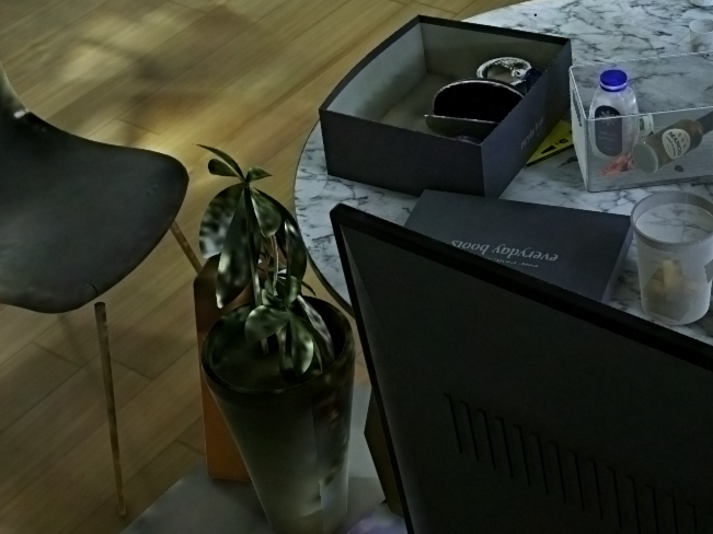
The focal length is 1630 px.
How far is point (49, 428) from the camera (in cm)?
309.8
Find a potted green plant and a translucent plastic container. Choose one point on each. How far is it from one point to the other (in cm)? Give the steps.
Potted green plant: pixel (292, 379), depth ~ 191.4 cm
Translucent plastic container: pixel (683, 252), depth ~ 202.2 cm
Offset in the image plane ~ 49.8 cm
Depth offset = 202.2 - 191.4 = 10.8 cm
Straight-line distance = sqrt(offset in the image plane**2 + depth offset**2) = sqrt(49.8**2 + 10.8**2) = 51.0 cm
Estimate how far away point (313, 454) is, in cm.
193.8
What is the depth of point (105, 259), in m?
2.776
